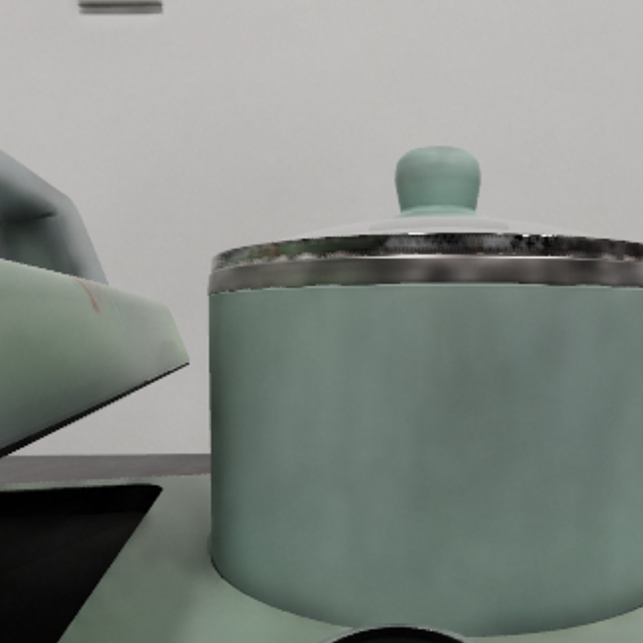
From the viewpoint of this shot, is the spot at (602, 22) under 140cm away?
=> yes
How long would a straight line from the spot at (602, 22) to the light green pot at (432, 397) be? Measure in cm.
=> 62.9cm
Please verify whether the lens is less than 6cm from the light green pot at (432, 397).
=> no
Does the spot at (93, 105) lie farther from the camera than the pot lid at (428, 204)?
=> yes
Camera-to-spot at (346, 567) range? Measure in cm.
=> 14.5cm
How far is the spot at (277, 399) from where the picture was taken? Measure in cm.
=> 15.6cm
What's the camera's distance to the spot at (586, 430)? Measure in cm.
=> 13.8cm
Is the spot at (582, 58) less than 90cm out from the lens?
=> yes
